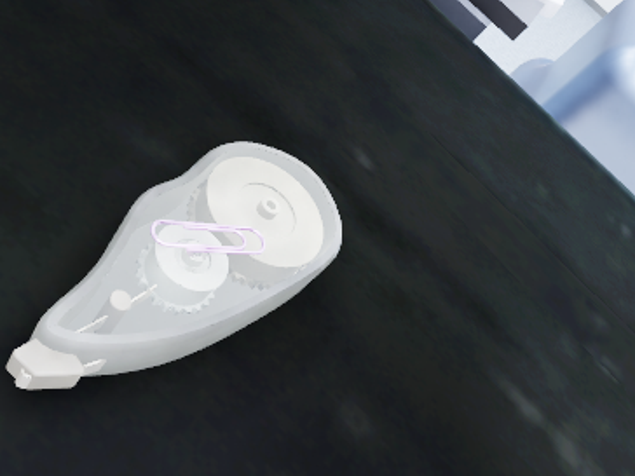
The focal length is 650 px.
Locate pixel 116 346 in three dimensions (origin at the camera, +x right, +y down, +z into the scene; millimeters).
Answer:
(-36, 19, 113)

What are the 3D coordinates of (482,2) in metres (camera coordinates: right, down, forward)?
(0.084, -0.122, 0.351)

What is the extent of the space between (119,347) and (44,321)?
14mm

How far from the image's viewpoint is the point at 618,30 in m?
0.507

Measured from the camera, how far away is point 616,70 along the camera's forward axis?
46.1 centimetres

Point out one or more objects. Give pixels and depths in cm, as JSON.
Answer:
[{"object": "paper clip", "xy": [189, 227], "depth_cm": 13.6}, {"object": "white correction tape dispenser", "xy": [166, 312], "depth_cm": 12.2}]

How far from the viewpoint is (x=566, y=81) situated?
1.656ft

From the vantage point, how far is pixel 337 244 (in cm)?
16.1

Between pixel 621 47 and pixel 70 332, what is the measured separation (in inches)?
18.00

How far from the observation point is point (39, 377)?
0.347ft

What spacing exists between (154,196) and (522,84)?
1.799 feet

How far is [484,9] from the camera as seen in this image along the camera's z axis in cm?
35.2

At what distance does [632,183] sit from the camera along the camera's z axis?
487mm

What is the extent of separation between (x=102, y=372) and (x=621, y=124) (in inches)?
17.31

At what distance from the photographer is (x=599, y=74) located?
1.540 feet
